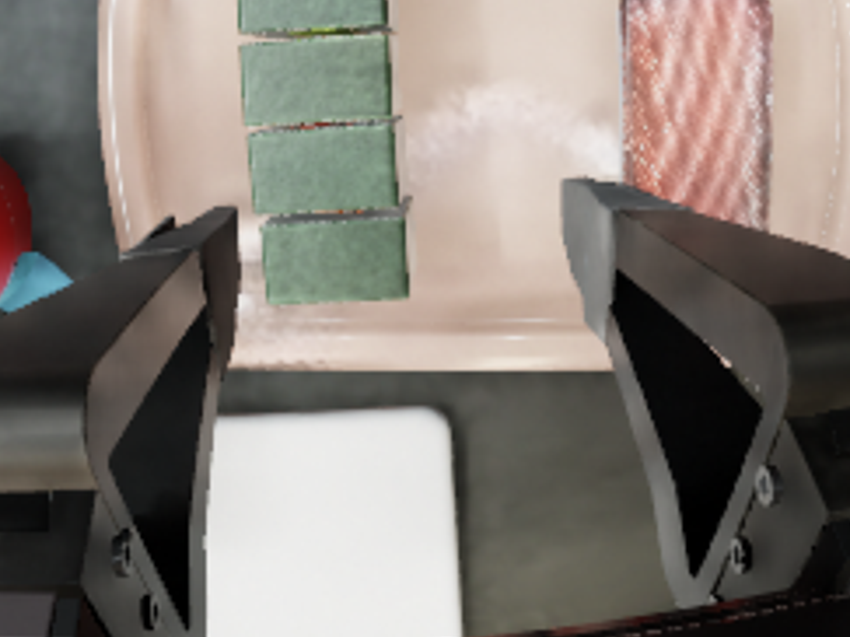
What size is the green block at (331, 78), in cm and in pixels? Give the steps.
Real size ≈ 3.7 cm
Edges: (241, 83), (397, 75)
Size in the image = √((397 − 241)² + (83 − 75)²) = 156 px
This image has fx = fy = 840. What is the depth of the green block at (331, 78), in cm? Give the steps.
Depth = focal length × real size / size in the image = 840 × 3.7 / 156 = 19.9 cm
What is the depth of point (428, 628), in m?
0.27
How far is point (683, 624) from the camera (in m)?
0.07
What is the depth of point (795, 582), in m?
0.07
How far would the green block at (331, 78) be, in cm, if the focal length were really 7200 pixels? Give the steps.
Depth = focal length × real size / size in the image = 7200 × 3.7 / 156 = 170.8 cm
